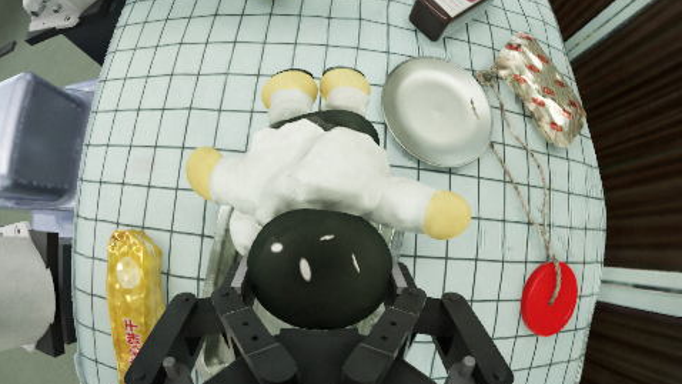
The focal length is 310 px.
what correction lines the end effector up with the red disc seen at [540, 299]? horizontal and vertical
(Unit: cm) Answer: right by 25.8 cm and down by 9.9 cm
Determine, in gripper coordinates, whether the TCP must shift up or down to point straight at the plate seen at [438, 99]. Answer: up
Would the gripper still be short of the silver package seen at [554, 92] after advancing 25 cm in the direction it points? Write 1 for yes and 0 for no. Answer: 0
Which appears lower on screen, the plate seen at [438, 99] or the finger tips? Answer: the finger tips
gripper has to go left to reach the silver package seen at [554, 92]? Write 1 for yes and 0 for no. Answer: 0
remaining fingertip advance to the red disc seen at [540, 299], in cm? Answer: 6.9 cm
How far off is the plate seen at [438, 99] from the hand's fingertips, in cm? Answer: 24.9 cm
